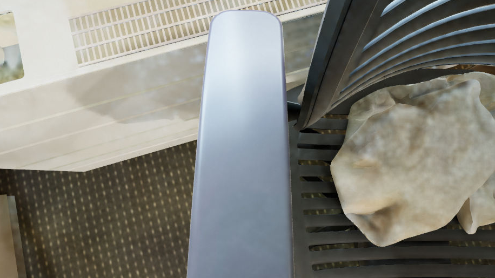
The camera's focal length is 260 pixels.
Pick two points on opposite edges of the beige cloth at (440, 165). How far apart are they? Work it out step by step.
Real span ≈ 20.4 cm
Endpoints: (428, 80), (448, 222)
Span in the image = √((448 - 428)² + (222 - 80)²) = 143 px
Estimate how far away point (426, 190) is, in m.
0.314
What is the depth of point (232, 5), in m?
0.269
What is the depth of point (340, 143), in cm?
41.5
